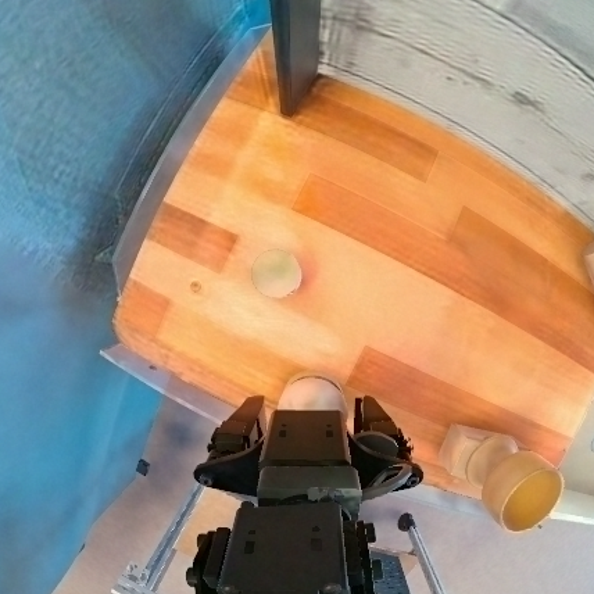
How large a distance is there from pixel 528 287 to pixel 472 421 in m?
0.109

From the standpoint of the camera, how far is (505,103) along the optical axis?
0.153m

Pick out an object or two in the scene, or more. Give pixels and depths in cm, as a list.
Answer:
- small cylinder (276, 262): 19.4 cm

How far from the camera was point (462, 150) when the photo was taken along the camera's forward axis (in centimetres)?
21.6

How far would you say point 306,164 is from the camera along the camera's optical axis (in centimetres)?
22.2

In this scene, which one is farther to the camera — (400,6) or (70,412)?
(70,412)

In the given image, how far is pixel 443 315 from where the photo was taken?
0.220 m

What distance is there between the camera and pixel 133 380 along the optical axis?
563 millimetres

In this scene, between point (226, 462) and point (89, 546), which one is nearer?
point (226, 462)

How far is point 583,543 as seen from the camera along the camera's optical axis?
2.423 ft

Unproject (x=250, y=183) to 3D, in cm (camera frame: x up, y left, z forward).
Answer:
(7.7, 3.2, 22.3)

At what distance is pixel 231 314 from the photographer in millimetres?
226

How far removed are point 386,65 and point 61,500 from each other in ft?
1.982

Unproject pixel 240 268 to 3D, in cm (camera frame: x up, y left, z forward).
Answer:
(1.9, 3.7, 22.5)

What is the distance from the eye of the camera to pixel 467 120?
19.1 centimetres

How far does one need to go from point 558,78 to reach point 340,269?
6.96 inches

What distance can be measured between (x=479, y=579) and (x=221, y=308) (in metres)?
1.275

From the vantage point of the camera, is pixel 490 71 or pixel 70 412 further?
pixel 70 412
